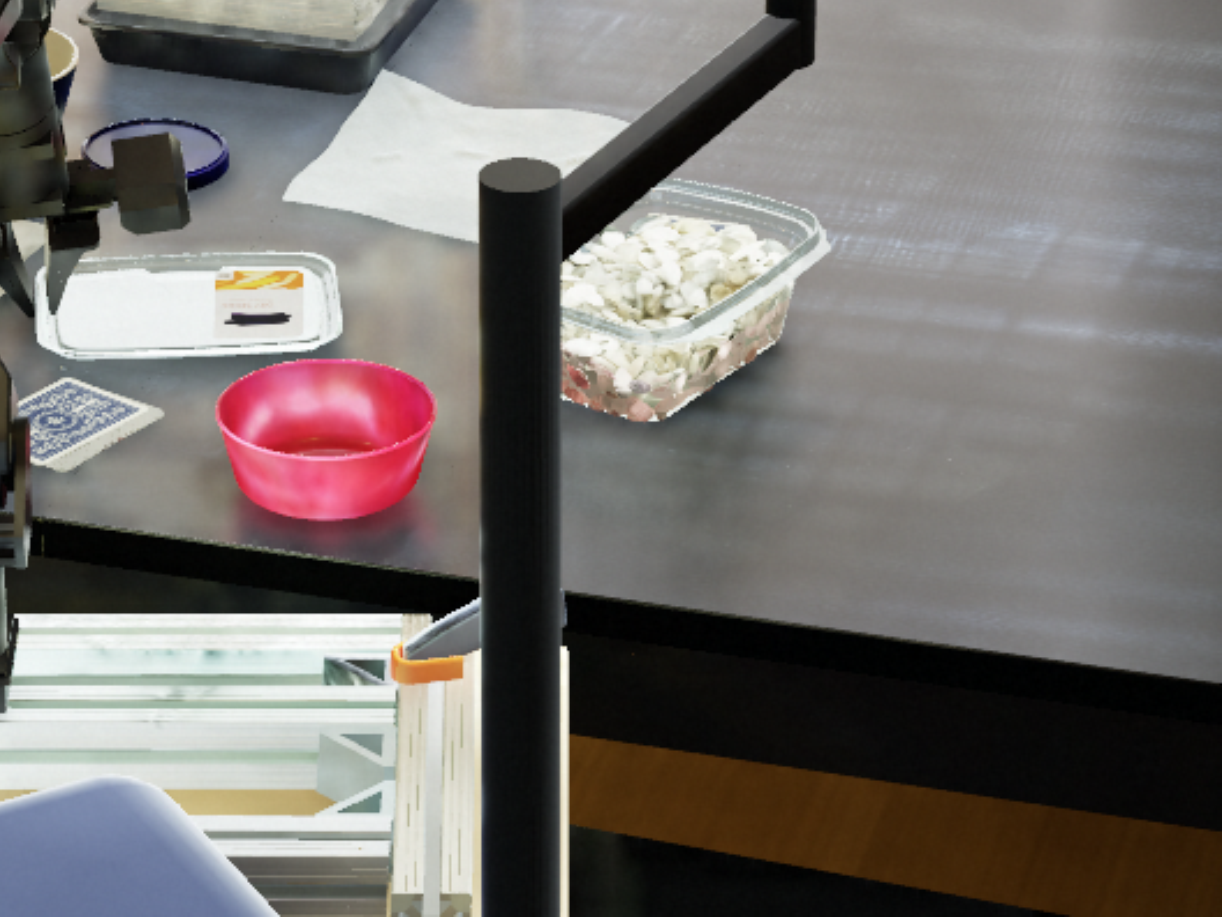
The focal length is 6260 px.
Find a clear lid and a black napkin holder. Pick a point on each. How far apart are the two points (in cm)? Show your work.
Clear lid: at (107, 325), depth ≈ 355.6 cm
Black napkin holder: at (292, 56), depth ≈ 384.5 cm
Difference across the image ≈ 19.6 cm
Depth difference = 384.5 - 355.6 = 28.9 cm
Total distance = √(difference across the image² + depth difference²) = √(19.6² + 28.9²) = 34.9 cm
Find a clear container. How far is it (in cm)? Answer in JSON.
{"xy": [642, 355], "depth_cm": 341.5}
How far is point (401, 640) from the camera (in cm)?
317.6
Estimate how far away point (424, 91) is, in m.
3.835
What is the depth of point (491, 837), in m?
2.732
